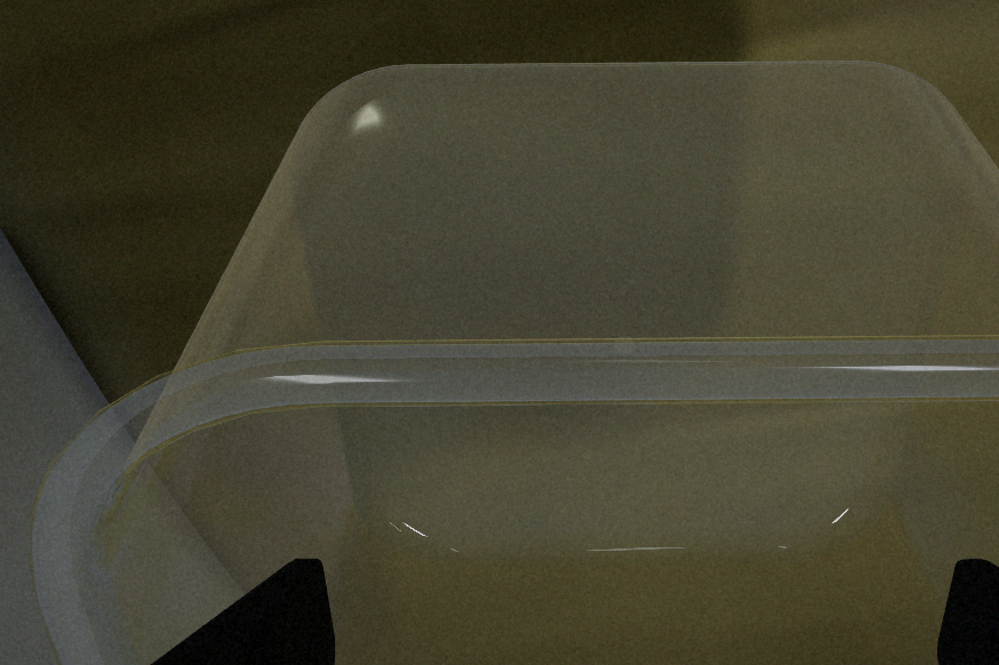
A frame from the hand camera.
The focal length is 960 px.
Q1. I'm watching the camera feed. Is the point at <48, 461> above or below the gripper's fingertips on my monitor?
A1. In the picture, the point at <48, 461> is above the gripper's fingertips.

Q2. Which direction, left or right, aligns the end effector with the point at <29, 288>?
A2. Confirmed: left.

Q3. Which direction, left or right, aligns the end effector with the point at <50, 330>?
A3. Confirmed: left.

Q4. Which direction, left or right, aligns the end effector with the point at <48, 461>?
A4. Confirmed: left.

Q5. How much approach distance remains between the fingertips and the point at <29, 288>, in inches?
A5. The point at <29, 288>: 3.3 in.

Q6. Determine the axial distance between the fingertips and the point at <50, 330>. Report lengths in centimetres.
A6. 8.4 cm.

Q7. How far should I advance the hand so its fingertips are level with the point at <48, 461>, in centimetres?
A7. It's 6.8 cm.

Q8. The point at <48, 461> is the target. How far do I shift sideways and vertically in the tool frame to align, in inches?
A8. Shift 4.2 in to the left and 1.1 in down.

